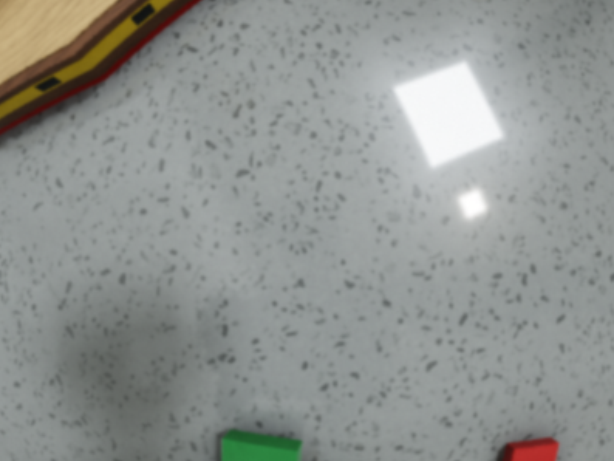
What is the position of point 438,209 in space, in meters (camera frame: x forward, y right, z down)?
(0.127, 0.042, -0.007)

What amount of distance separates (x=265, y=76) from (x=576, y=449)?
0.595 feet

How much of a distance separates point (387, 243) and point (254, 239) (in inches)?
1.63

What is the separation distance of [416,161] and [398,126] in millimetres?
13

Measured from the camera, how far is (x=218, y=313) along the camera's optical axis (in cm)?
12.7

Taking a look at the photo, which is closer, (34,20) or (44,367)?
(34,20)

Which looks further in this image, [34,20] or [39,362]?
[39,362]

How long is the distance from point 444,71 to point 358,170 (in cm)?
4.7

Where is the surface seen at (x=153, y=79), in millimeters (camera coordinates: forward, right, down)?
(130, -52, -53)

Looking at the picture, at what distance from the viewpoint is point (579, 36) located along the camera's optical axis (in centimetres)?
12.8

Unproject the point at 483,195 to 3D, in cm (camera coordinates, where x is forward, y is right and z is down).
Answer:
(12.7, 5.8, -1.1)

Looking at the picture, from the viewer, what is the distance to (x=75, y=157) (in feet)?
0.424

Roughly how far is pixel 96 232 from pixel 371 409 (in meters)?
0.110

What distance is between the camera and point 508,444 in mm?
122

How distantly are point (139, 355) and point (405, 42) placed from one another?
139 mm

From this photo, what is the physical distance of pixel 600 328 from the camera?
0.124 metres

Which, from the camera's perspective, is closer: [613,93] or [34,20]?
[34,20]

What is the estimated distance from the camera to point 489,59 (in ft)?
0.419

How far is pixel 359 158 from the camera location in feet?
0.418

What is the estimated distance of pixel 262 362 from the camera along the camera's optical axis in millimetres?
126

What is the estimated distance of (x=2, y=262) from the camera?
12.9cm
